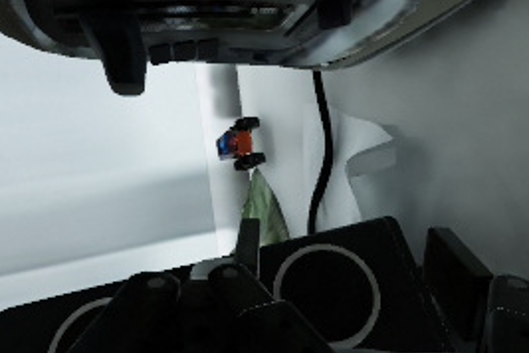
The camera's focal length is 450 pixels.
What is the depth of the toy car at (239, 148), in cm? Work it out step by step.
Physical span ≈ 5.4 cm
Opposite edges: (235, 121), (243, 170)
Apparent span = √((243 - 235)² + (170 - 121)²) = 50 px
Distance = focal length · physical span / apparent span = 450 · 5.4 / 50 = 48.6 cm
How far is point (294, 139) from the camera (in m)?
0.397
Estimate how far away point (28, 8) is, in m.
0.152
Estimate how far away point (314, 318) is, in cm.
17.1
